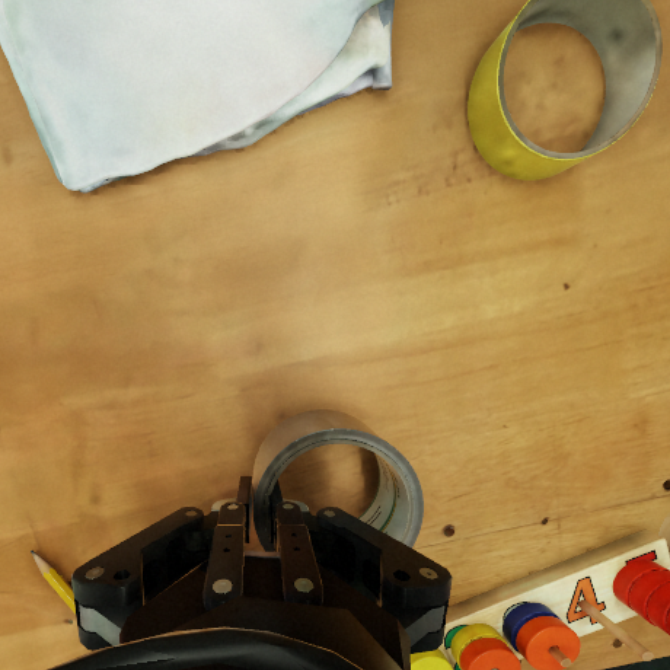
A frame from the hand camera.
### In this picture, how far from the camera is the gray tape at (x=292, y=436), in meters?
roughly 0.178 m

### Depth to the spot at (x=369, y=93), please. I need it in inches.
roughly 9.5 in

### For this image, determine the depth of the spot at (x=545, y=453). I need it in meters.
roughly 0.271 m

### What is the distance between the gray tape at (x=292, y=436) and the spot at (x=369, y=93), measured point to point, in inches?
roughly 7.8 in

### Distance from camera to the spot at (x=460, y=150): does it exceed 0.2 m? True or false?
true

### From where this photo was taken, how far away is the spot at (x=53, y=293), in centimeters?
roughly 18.9 cm

